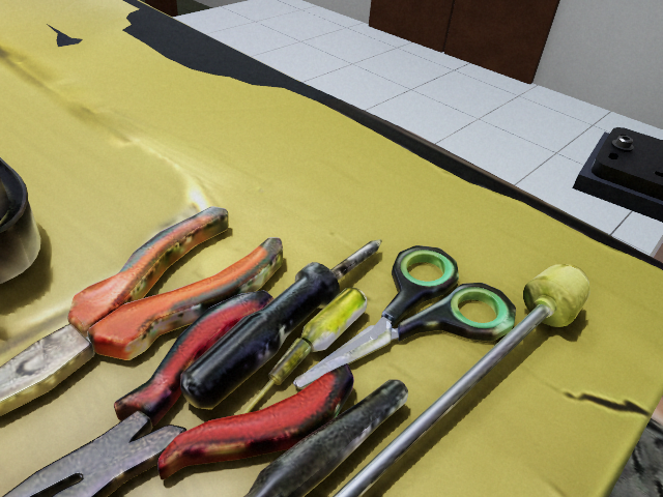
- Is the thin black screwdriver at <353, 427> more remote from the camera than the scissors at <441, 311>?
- no
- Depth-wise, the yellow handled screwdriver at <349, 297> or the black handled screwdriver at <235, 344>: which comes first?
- the black handled screwdriver
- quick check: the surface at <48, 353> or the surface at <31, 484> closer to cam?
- the surface at <31, 484>
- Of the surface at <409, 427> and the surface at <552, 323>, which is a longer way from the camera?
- the surface at <552, 323>
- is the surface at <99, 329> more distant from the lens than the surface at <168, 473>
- yes
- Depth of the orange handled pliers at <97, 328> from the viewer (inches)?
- 9.6 inches
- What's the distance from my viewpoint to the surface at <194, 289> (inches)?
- 10.5 inches
